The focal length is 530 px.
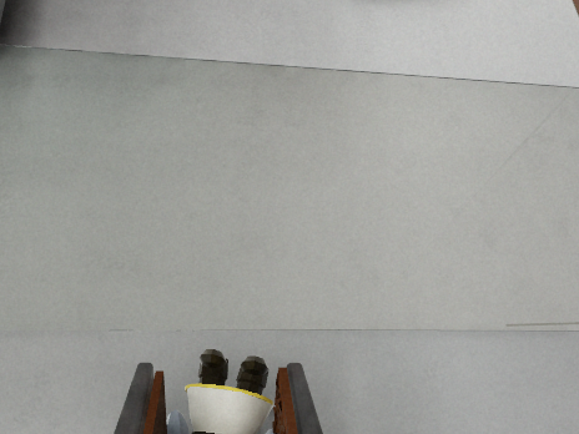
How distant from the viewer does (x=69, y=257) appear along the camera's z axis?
0.19 m

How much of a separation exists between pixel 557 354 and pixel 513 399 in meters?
0.03

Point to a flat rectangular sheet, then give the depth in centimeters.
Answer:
(369, 226), 21.9 centimeters

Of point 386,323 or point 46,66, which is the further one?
point 46,66

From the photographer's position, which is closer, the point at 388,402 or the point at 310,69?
the point at 388,402

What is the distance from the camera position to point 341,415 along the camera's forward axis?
7.20 inches

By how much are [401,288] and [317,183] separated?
5.4cm

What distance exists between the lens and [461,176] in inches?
9.38

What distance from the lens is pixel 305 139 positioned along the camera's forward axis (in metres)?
0.23

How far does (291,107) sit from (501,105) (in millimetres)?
98

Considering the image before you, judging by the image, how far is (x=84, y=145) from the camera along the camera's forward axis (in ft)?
0.70

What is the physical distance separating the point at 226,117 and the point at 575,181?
6.05 inches

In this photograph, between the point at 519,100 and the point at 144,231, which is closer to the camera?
the point at 144,231

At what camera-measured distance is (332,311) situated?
199 millimetres

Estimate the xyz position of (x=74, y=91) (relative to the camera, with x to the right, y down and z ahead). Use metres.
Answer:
(-0.095, -0.055, 0.227)

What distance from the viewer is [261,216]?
21.3 cm

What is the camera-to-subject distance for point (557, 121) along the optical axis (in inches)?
10.30

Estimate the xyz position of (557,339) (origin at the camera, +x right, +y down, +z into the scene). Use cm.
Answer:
(9.9, 4.6, 21.0)
